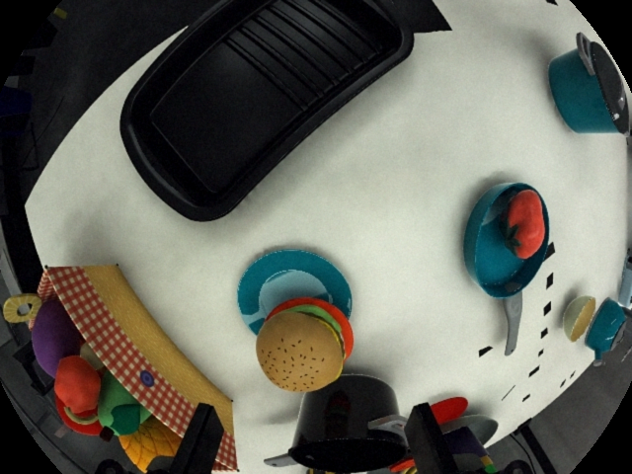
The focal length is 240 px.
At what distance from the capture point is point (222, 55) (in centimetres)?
15.8

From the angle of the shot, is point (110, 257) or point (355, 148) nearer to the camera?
point (355, 148)

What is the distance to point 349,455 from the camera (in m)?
0.195

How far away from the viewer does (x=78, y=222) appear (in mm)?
192

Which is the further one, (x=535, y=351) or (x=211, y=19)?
(x=535, y=351)

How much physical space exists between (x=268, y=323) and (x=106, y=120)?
271 millimetres

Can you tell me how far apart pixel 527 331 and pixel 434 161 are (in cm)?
28.6

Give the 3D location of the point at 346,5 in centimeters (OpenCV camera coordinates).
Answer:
(2.7, -20.4, 13.9)

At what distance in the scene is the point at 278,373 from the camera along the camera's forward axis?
147mm

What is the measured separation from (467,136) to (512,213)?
0.080 metres

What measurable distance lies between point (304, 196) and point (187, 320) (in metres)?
0.177

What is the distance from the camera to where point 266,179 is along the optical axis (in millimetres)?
185

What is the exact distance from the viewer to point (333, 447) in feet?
0.675

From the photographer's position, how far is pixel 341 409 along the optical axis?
0.560ft

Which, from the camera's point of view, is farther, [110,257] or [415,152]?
[110,257]

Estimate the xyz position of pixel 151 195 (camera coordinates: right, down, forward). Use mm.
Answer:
(-156, -40, 187)

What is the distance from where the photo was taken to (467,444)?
19.6cm
